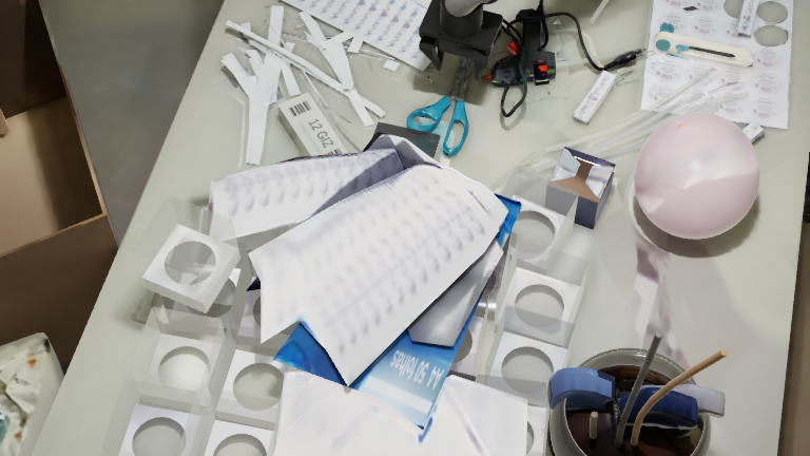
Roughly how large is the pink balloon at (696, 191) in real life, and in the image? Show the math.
Real size ≈ 16.6 cm
Endpoints: (696, 111), (696, 238)
Size in the image = 238 − 111 = 127 px
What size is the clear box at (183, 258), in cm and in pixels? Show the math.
Real size ≈ 12.5 cm
Endpoints: (167, 297), (205, 209)
Size in the image = √((205 − 167)² + (297 − 209)²) = 96 px
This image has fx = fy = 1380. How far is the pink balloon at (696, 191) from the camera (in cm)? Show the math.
Depth = focal length × real size / size in the image = 1380 × 16.6 / 127 = 180.4 cm
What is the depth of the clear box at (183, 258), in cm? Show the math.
Depth = focal length × real size / size in the image = 1380 × 12.5 / 96 = 179.7 cm
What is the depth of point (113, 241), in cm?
187.4
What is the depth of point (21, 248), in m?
1.79
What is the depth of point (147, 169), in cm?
289.9
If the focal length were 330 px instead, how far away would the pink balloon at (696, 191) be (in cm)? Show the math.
Depth = focal length × real size / size in the image = 330 × 16.6 / 127 = 43.1 cm
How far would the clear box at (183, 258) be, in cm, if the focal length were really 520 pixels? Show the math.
Depth = focal length × real size / size in the image = 520 × 12.5 / 96 = 67.7 cm
